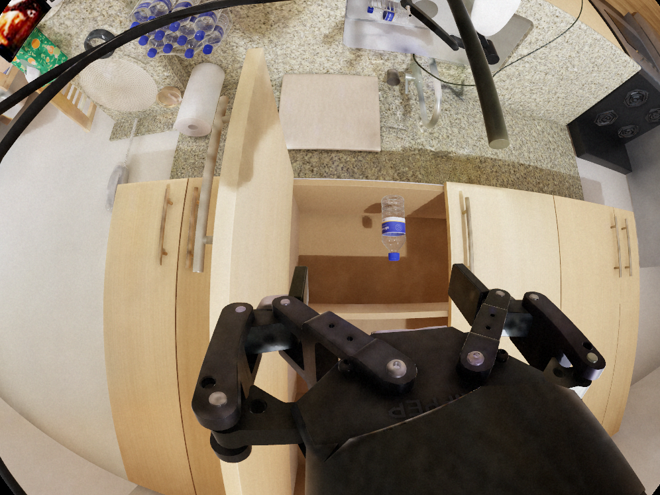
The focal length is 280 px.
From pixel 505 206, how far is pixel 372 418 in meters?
0.798

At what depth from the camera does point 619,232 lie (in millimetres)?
677

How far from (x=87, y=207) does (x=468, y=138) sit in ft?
5.881

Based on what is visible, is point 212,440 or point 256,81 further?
point 256,81

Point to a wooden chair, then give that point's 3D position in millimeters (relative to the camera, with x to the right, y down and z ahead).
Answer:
(69, 111), at (-1108, -570, 709)

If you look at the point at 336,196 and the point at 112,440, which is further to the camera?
the point at 112,440

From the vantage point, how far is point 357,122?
100.0 centimetres

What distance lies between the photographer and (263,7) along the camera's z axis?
25.70 inches

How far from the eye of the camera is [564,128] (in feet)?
3.523

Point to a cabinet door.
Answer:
(133,272)

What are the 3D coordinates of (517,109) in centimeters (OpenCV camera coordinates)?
(95.0, -69.7, 106.8)

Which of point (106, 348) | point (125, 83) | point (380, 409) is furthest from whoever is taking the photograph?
point (125, 83)

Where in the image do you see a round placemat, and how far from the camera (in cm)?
(120,78), 73.3 cm

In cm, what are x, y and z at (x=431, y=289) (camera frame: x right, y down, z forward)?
(36.9, 15.2, 96.2)

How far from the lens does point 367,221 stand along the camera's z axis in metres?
0.990

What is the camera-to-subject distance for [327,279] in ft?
3.152

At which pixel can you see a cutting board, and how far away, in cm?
(350,114), 100.1 cm

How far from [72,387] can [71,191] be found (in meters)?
1.021

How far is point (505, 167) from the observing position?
3.355ft

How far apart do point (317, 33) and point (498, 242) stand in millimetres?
907

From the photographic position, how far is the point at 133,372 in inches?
23.42

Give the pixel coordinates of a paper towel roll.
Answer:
[207,79]
